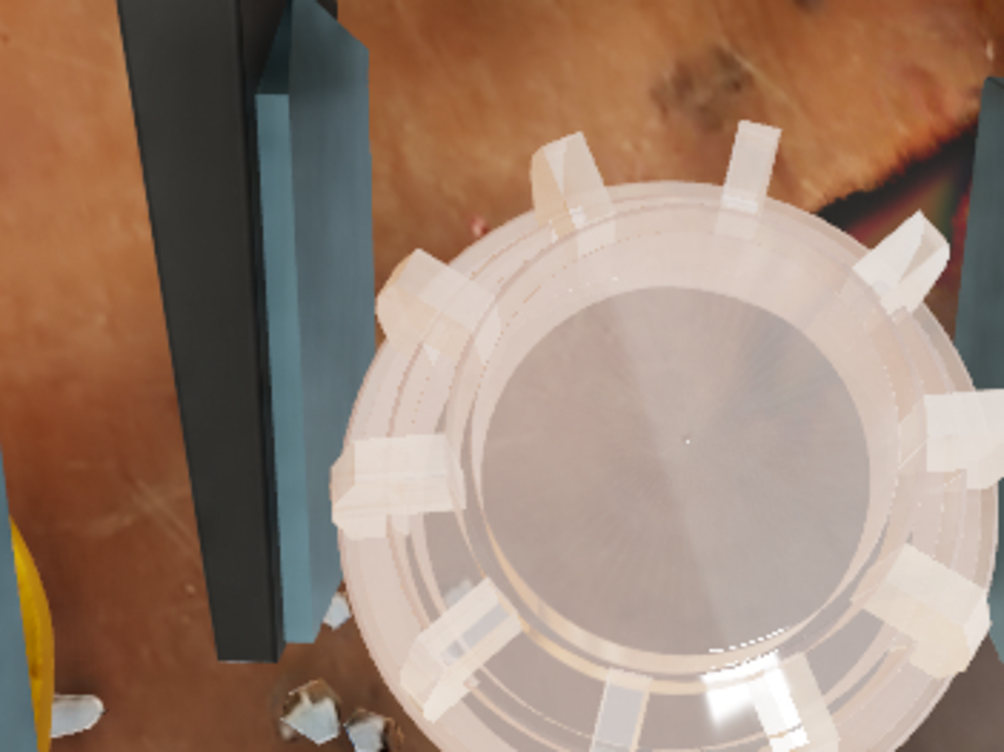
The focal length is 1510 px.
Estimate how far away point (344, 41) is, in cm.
11.2
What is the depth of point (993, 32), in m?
0.257
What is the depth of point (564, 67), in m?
0.254
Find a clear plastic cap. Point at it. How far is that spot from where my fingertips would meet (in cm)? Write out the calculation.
Where the fingertips would meet: pixel (672, 682), depth ≈ 6.8 cm
Clear plastic cap: pixel (570, 599), depth ≈ 7.2 cm
Forward = object depth - fingertip depth = 7.2 - 6.8 = 0.4 cm
Right of the fingertips ≈ -0.5 cm
Down from the fingertips ≈ -0.3 cm
Distance = √(forward² + right² + down²) = √(0.4² + (-0.5)² + (-0.3)²) = 0.7 cm
